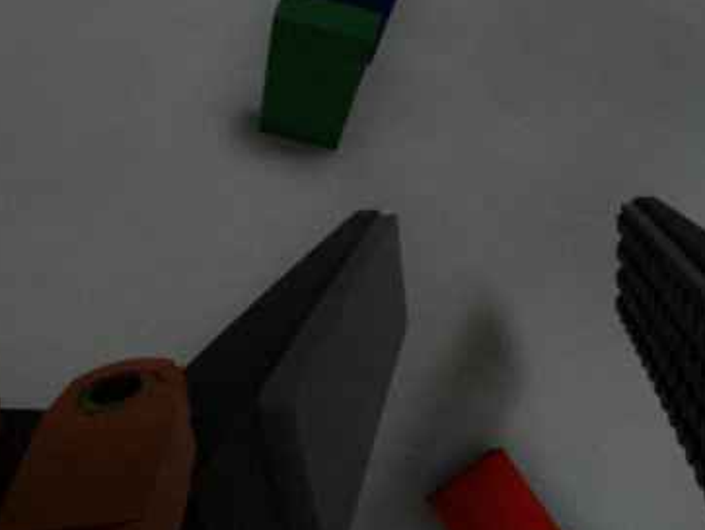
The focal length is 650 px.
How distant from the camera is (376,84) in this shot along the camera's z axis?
159 millimetres

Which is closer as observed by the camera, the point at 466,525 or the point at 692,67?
the point at 466,525

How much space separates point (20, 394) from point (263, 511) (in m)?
0.097

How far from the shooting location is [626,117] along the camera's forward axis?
0.563ft

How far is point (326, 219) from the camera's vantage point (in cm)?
14.5

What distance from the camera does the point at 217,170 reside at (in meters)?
0.145

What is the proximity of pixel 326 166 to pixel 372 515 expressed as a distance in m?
0.078

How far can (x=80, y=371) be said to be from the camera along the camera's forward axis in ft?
0.414

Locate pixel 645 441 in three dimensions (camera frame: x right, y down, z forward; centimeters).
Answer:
(7.1, 4.3, 14.2)

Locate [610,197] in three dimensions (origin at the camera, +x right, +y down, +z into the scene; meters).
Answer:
(0.068, -0.019, 0.162)

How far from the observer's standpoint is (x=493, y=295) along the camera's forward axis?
0.147 meters

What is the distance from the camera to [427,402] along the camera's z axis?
13.6 cm

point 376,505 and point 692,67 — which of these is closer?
point 376,505

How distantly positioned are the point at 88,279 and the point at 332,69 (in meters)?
0.067

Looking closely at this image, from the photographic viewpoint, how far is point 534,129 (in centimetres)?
16.4

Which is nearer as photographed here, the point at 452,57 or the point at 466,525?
the point at 466,525

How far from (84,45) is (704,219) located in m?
0.175
